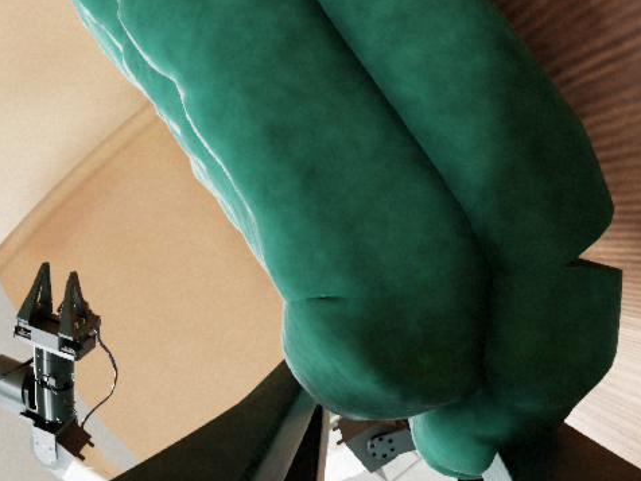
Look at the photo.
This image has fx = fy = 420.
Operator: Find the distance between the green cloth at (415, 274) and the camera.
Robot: Maybe 4.0 cm.
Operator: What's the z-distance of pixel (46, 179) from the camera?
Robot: Its depth is about 91.7 cm.
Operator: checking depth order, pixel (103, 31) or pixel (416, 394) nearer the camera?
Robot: The closer one is pixel (416, 394).
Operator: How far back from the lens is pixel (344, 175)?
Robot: It's about 4.1 cm away.
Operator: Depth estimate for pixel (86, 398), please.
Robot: 100.1 cm.
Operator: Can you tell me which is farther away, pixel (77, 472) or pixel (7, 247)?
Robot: It's pixel (7, 247).
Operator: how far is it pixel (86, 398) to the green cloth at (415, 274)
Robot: That's roughly 124.7 cm.
